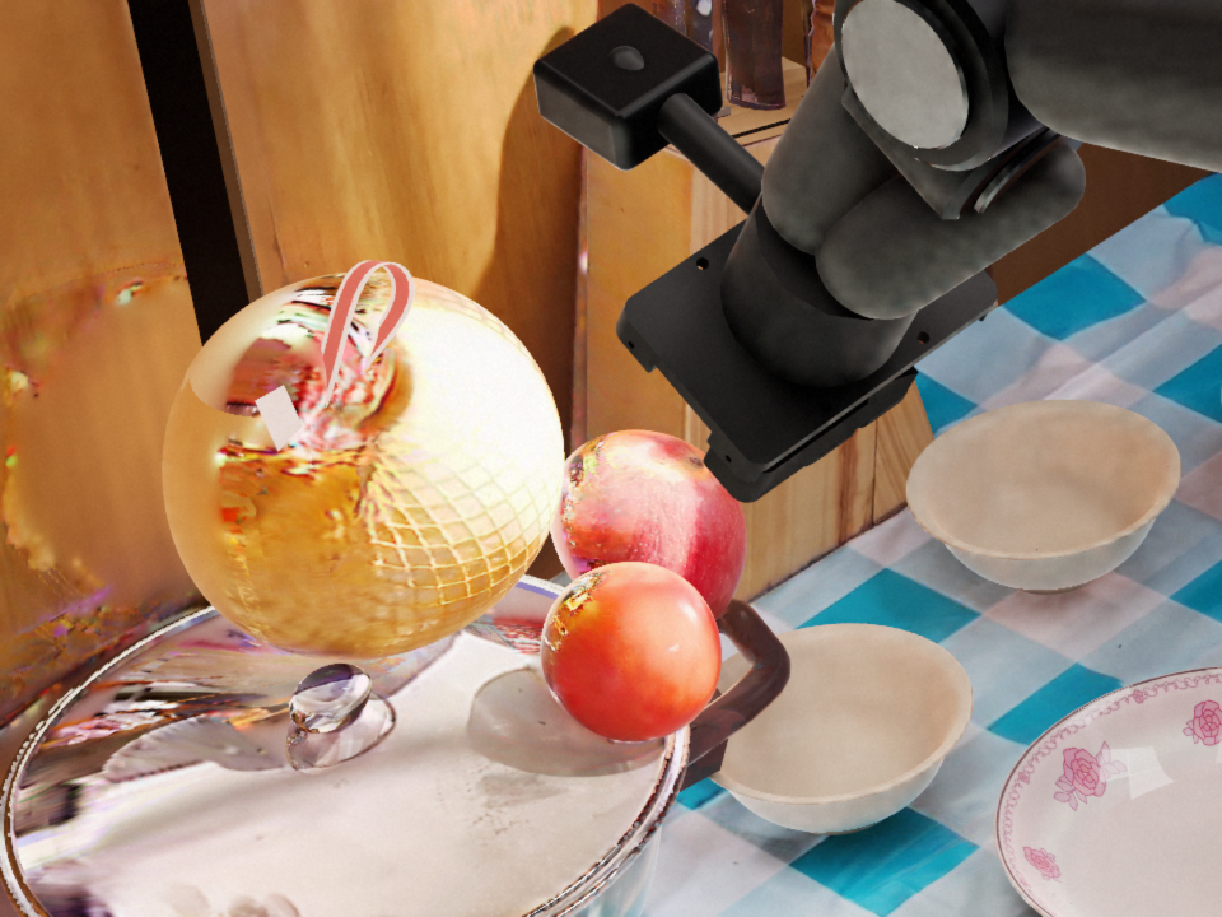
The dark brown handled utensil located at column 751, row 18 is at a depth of 1.97 m.
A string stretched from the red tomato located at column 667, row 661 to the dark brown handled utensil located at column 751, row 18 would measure 0.31 m.
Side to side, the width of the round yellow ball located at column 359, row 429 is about 0.15 m.
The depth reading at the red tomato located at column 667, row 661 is 1.79 m.
